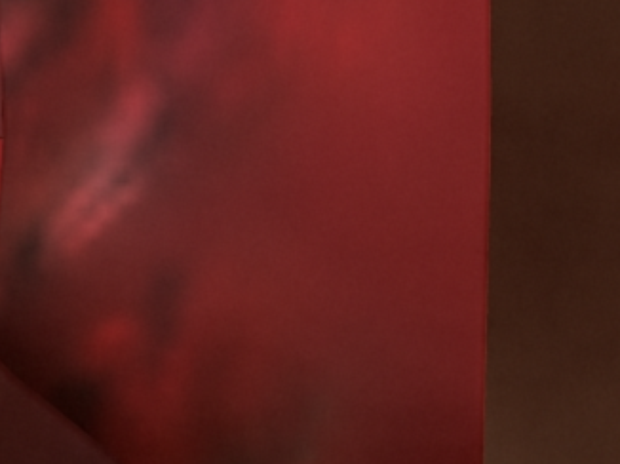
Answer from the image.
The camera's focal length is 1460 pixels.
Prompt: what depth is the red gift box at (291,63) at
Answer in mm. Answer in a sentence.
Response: Seen from the camera, the red gift box at (291,63) lies at a depth of 157 millimetres.

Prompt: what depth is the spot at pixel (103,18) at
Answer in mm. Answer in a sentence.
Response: Seen from the camera, the spot at pixel (103,18) lies at a depth of 158 millimetres.

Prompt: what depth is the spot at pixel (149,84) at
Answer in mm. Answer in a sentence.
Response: Seen from the camera, the spot at pixel (149,84) lies at a depth of 159 millimetres.

